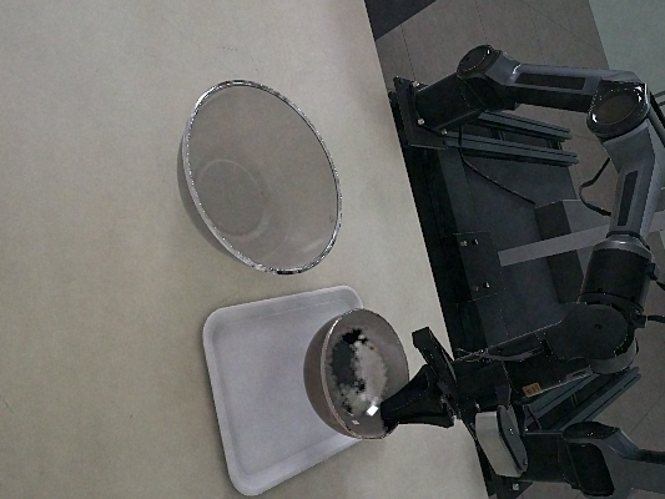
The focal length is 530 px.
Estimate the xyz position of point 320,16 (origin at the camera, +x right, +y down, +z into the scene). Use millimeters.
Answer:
(-20, -371, 843)

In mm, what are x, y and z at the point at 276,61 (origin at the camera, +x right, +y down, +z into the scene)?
(-79, -264, 740)

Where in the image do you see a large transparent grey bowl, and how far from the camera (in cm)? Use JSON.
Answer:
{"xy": [242, 195], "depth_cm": 63.4}

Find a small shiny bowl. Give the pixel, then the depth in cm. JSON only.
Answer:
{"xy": [348, 373], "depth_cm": 60.4}

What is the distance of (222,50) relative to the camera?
671 mm

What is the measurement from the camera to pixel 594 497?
30.18 inches

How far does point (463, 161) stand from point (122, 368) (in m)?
0.80

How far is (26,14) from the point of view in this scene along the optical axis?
0.49m

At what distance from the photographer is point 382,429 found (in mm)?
567

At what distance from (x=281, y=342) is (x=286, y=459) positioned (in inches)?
5.10

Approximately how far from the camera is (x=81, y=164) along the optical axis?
1.637 ft

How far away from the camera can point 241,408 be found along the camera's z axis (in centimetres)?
56.0

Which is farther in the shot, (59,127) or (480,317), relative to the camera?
(480,317)

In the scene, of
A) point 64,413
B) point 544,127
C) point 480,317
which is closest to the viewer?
point 64,413

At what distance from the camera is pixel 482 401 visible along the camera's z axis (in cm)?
53.5

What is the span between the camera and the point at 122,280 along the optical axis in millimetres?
502

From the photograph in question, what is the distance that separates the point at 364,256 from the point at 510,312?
43.9cm

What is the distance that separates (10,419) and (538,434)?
73.7 centimetres

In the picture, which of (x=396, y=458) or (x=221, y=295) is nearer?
(x=221, y=295)
